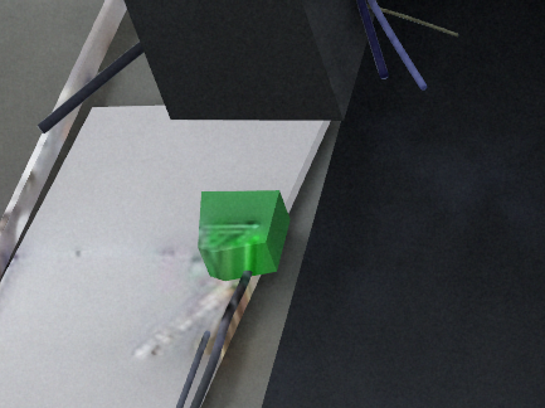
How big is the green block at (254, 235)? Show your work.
Actual size ≈ 7.6 cm
Opposite edges: (198, 235), (286, 235)
Apparent size = 286 - 198 = 88 px
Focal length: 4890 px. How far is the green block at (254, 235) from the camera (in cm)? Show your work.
Depth = focal length · actual size / apparent size = 4890 · 7.6 / 88 = 422.3 cm
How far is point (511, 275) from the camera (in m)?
3.819
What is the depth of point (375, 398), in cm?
377.8
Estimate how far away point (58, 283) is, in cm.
413.3
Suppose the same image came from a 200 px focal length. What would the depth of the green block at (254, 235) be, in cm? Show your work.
Depth = focal length · actual size / apparent size = 200 · 7.6 / 88 = 17.3 cm
